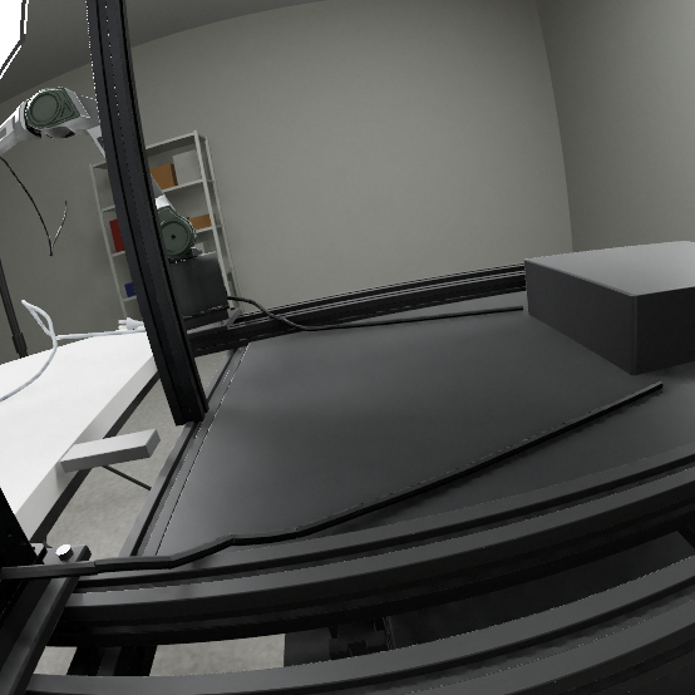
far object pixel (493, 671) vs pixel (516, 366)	Pixel (516, 366).
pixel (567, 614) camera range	14.0 cm.
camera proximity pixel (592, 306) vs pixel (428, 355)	Pixel (592, 306).
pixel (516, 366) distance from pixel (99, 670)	39.2 cm.
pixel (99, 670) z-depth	17.9 cm.
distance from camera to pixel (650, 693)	37.8 cm.
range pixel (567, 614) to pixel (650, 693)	46.1 cm.
